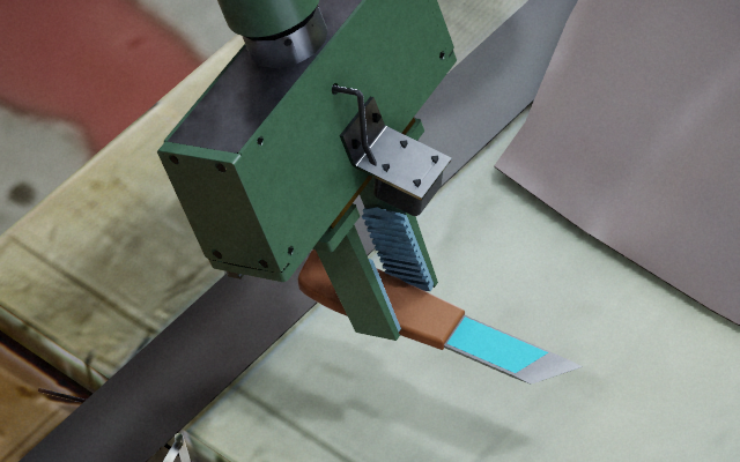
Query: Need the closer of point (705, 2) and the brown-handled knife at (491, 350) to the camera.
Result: the brown-handled knife at (491, 350)
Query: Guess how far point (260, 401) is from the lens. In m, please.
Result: 1.40 m
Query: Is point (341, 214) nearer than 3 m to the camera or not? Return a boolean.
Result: true
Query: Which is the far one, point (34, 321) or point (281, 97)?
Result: point (34, 321)
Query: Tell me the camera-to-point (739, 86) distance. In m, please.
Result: 1.52 m
